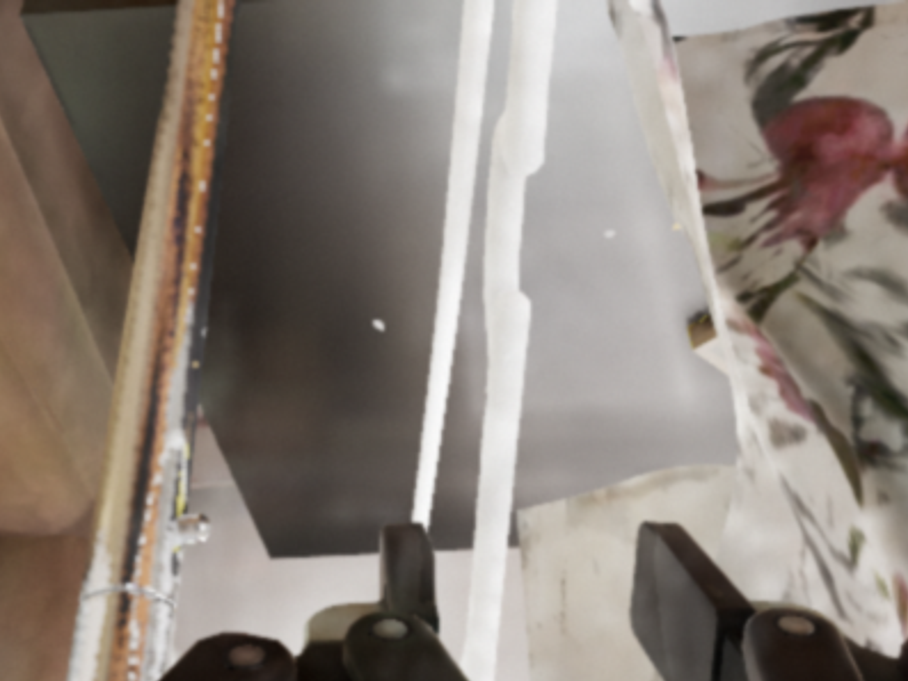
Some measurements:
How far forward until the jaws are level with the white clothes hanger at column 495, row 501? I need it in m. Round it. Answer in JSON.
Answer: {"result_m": 0.02}
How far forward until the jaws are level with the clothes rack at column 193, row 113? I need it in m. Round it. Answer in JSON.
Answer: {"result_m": 0.20}
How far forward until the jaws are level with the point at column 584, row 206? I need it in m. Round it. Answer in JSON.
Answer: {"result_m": 0.38}
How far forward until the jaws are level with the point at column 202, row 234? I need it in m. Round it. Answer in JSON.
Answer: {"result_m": 0.16}
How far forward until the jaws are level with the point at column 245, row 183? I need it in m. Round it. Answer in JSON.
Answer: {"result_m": 0.37}
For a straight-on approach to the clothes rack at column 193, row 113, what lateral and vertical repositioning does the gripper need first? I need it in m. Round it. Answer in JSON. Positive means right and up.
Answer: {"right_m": -0.09, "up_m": 0.08}
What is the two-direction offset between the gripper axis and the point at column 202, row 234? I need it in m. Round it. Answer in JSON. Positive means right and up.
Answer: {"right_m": -0.08, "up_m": 0.04}
